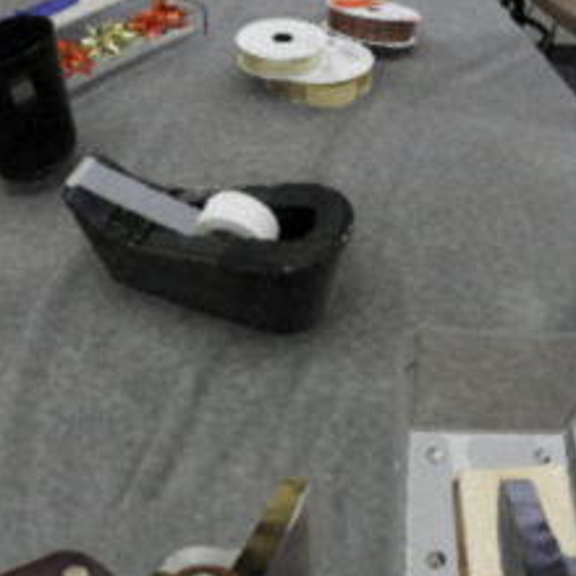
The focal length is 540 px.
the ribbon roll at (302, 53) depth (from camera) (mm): 414
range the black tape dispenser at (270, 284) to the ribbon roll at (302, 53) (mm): 249
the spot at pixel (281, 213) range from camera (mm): 278
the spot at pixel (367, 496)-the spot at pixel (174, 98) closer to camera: spot at pixel (367, 496)
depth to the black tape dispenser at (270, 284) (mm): 254
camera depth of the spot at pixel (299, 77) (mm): 426
